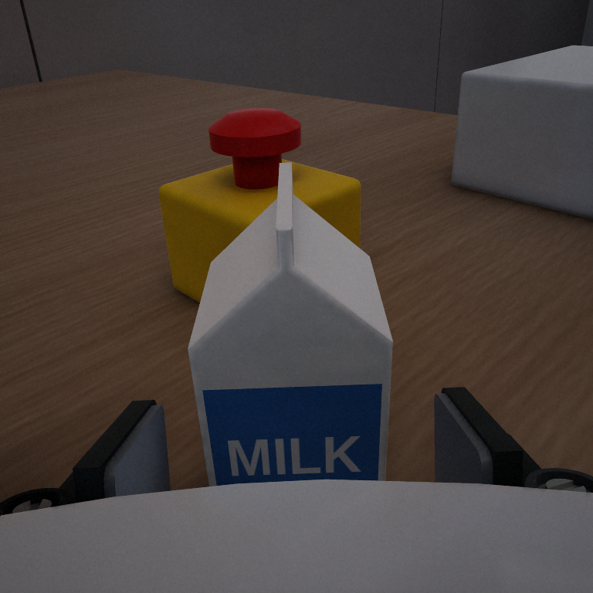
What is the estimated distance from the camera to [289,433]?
0.130m

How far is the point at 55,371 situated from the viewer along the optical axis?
238 mm

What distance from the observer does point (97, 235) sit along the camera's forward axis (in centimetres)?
35.9

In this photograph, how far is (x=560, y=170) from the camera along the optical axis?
352mm

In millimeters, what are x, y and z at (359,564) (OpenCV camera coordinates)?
(5, 23, 49)

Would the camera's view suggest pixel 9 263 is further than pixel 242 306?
Yes

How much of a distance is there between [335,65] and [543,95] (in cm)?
116.2

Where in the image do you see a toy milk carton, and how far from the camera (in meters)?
(297, 282), 0.111 meters

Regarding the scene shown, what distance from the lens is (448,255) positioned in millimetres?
317

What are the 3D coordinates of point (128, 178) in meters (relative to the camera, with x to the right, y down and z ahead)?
(-0.132, -0.092, 0.457)

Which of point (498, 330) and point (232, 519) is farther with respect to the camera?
point (498, 330)

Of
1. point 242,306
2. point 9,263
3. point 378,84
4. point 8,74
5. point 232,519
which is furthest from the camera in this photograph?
point 378,84

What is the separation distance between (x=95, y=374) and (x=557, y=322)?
197mm

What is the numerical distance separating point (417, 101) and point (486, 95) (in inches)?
57.22

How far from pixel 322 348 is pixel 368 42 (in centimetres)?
152.3

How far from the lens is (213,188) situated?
0.851 feet

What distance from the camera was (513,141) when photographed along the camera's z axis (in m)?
0.367

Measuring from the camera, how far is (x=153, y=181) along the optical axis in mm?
448
